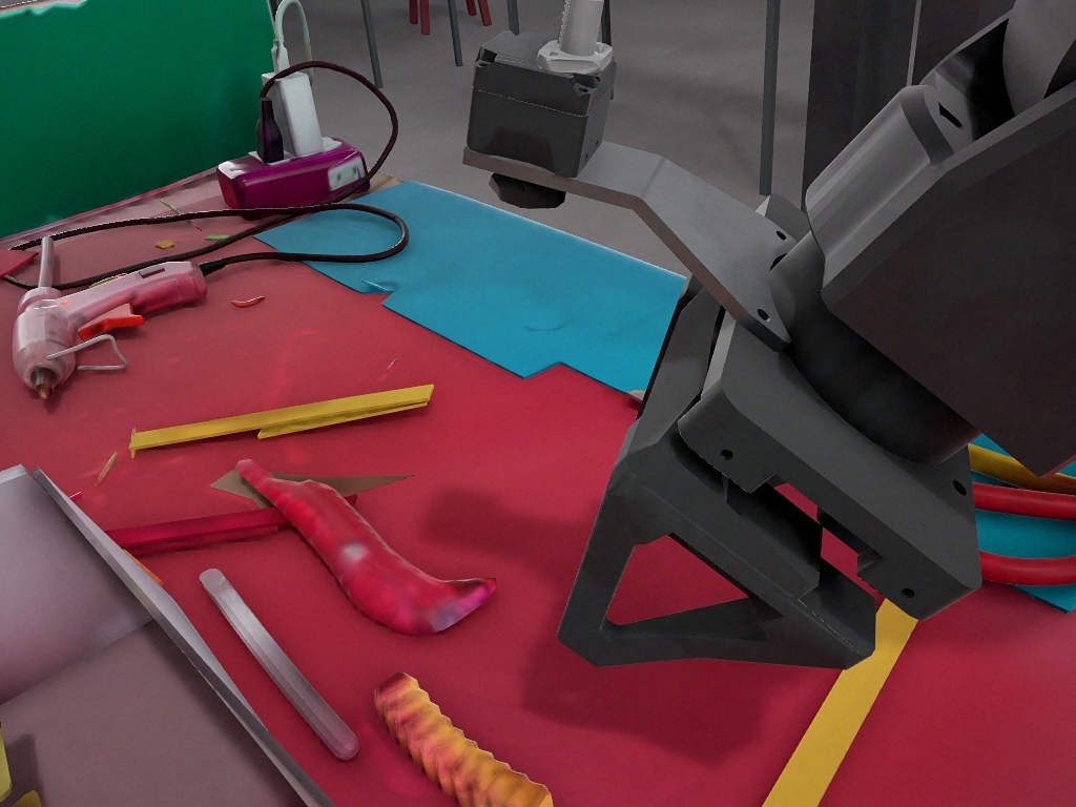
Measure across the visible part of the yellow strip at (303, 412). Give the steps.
True span: about 14.7 cm
Edge pixels: (131, 441), (431, 391)
Span in pixels = sqrt((431 - 131)^2 + (441 - 391)^2) = 304 px
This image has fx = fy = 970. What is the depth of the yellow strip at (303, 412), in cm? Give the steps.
Distance from the camera = focal length * true span / span in pixels = 970 * 14.7 / 304 = 46.9 cm
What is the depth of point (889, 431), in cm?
19.4
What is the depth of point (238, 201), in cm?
70.8
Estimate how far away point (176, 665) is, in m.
0.342
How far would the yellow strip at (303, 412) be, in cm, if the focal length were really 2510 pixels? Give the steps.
Distance from the camera = focal length * true span / span in pixels = 2510 * 14.7 / 304 = 121.4 cm
